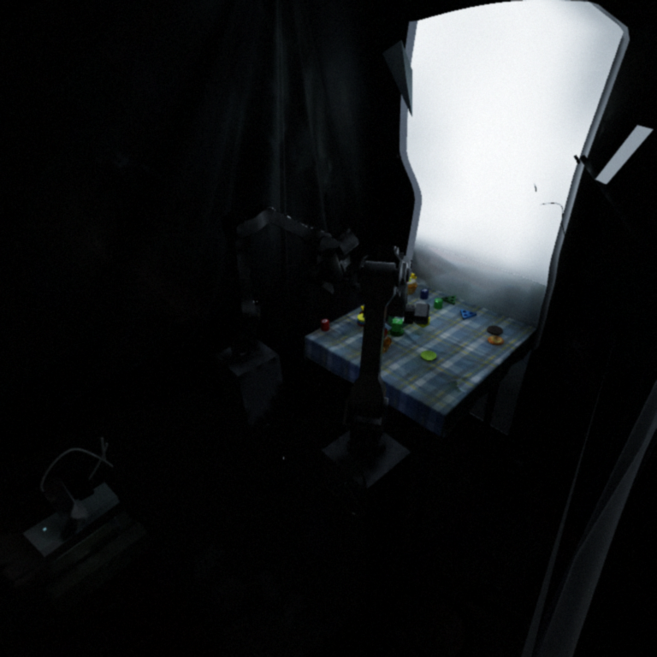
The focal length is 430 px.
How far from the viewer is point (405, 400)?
1100 millimetres

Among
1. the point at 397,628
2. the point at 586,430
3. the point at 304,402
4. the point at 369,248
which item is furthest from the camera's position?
the point at 304,402

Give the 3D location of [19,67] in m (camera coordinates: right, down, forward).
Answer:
(-0.665, -0.562, 0.916)

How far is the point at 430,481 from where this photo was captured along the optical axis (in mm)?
1738

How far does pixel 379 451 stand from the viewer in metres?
0.922

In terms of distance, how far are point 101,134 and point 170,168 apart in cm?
17.9

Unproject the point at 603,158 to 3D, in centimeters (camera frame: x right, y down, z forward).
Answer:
(74.0, -45.7, 114.5)

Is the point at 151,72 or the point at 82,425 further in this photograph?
the point at 82,425

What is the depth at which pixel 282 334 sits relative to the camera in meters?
1.805

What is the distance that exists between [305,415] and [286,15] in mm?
1582

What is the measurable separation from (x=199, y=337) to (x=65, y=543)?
35.74 inches

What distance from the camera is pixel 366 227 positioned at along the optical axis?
1762 mm

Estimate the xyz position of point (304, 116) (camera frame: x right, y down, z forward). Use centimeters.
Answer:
(-7.9, -68.9, 138.6)

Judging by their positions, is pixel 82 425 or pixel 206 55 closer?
pixel 206 55

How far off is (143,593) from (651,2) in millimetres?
2164

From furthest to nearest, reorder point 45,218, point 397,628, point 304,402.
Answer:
point 304,402 > point 397,628 > point 45,218

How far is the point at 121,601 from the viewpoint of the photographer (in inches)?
55.62

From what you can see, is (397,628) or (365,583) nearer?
(365,583)

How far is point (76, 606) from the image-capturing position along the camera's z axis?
140.9cm

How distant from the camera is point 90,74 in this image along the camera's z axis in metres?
0.996

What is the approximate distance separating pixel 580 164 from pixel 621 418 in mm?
779

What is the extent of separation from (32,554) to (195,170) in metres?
1.506

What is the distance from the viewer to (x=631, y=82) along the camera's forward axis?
3.409ft
